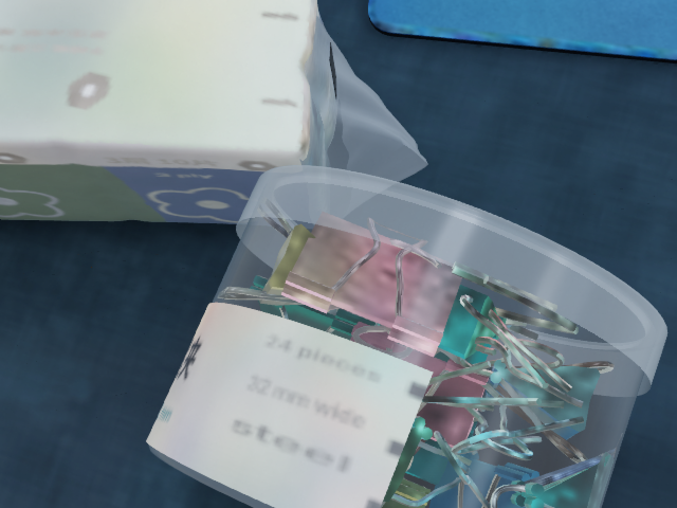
Of pixel <239, 365> and pixel <83, 96>, the lower depth value goes to pixel <239, 365>.
Along the camera's viewing axis, pixel <337, 376> is 184 mm out.
The estimated depth of pixel <390, 25> from the camera is 308 mm.
The camera is separated from pixel <259, 70> by 228 mm.
